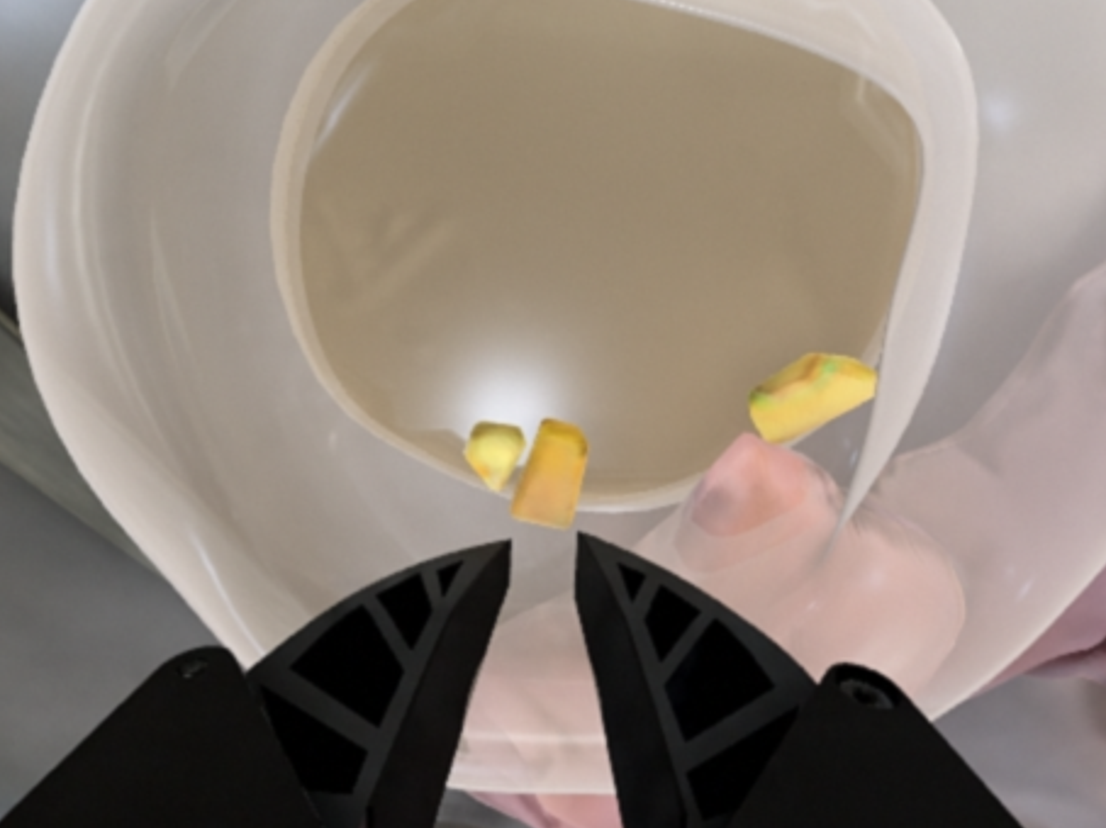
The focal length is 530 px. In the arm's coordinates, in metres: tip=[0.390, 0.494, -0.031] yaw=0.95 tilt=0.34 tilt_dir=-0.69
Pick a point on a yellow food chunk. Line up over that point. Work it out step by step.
Yellow food chunk: at (532, 502)
Spot straight below the gripper: (545, 504)
Gap right in the image ≈ -0.004 m
Gap up in the image ≈ 0.000 m
Image right, in the arm's axes = (cos(yaw), sin(yaw)) = (cos(0.95), sin(0.95)) = (0.582, 0.813)
Image up, in the arm's axes = (-sin(yaw), cos(yaw)) = (-0.813, 0.582)
Move = gap right · image right + gap up · image up = -0.004 · (0.582, 0.813) + 0.000 · (-0.813, 0.582) = (-0.002, -0.003) m
New position = tip + move = (0.390, 0.494) + (-0.002, -0.003) = (0.388, 0.491) m
Length of the move = √((-0.002)² + (-0.003)²) = 0.004 m
Lined up before the move (within 0.02 m)? 0.004 < 0.02, so yes
